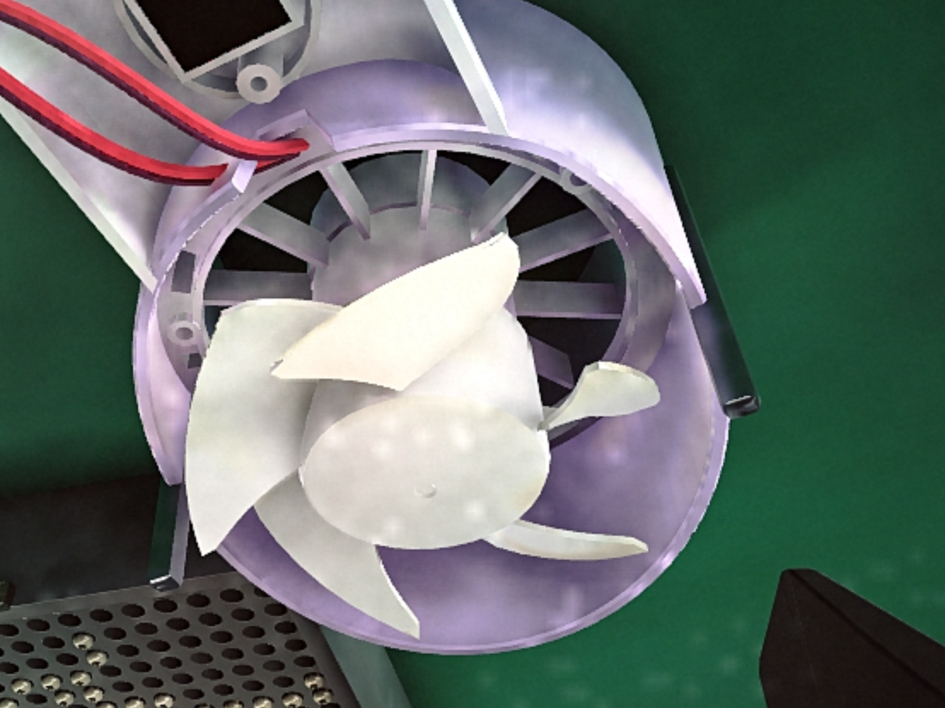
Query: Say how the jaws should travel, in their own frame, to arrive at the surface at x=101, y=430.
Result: 36 millimetres to the left, 19 millimetres down, 63 millimetres forward
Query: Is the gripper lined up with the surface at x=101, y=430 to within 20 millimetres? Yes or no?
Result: no
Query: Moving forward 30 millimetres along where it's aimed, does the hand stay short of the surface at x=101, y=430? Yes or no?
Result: yes
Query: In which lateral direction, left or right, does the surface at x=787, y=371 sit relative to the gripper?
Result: right
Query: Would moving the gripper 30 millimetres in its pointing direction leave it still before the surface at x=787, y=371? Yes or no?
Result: yes
